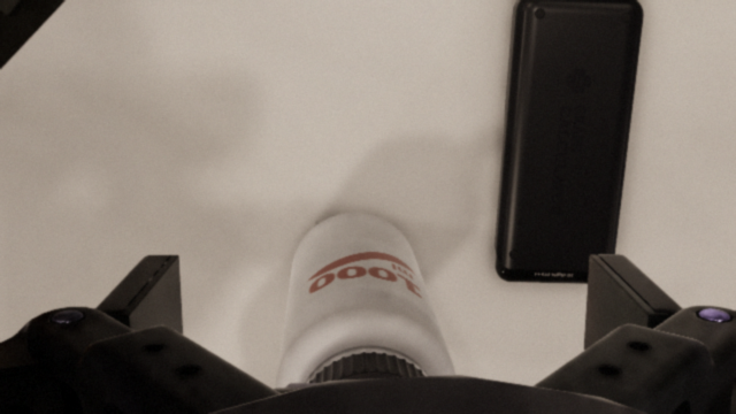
(1) Does the TCP fall short of the white water bottle at 390,314 after 100 millimeters along its heading? Answer yes or no.
Solution: Yes
(2) Report the horizontal and vertical correction that brings the gripper in line with the white water bottle at 390,314. Answer in a sentence.
Solution: Correction is 7 millimeters right and 79 millimeters down.
(3) How far forward until the jaws are level with the black calculator at 572,280? Tell me briefly.
Solution: 376 millimeters.
